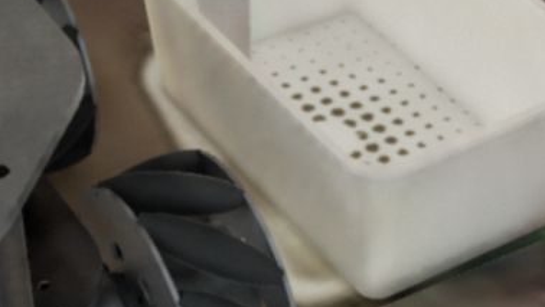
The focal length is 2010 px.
The spot at (264, 38) is more remote from the camera than the spot at (180, 288) by 42 cm.
The spot at (214, 51) is at a depth of 154 cm.
From where the picture was taken, the spot at (82, 150) is about 155 cm away.
Comparing the spot at (260, 12) with the spot at (178, 291), the object at greater depth is the spot at (260, 12).
Measured in 3D, the distance from the spot at (178, 291) to the spot at (163, 258) is 6 cm.
The distance from the camera to the spot at (163, 258) is 133 cm.
